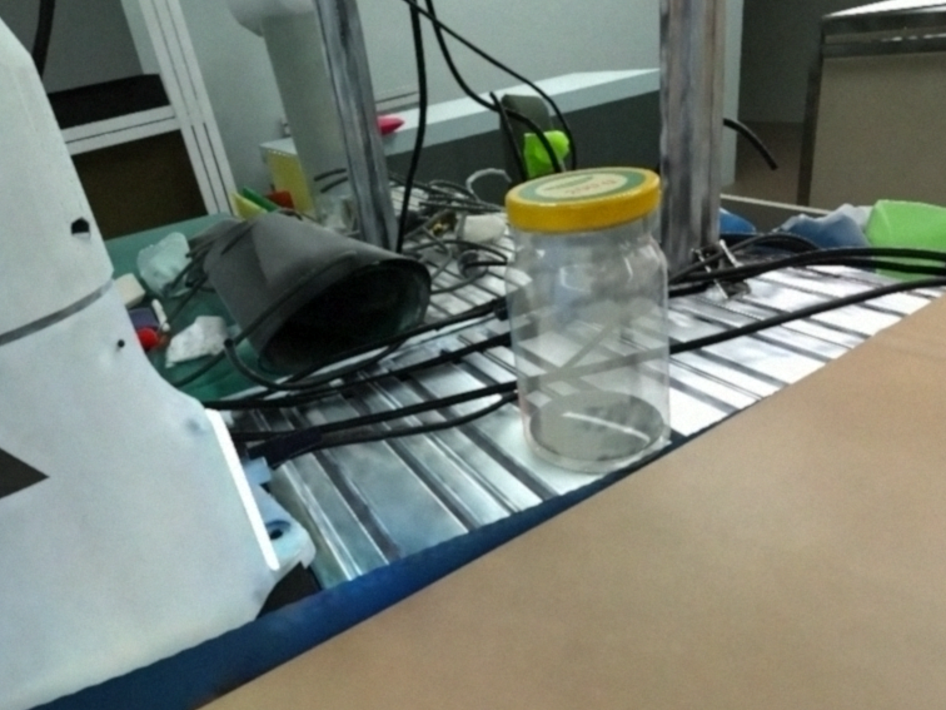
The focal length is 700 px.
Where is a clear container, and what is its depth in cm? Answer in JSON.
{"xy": [588, 348], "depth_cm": 31.2}
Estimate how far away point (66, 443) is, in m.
0.221
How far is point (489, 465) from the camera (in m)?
0.370
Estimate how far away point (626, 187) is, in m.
0.302
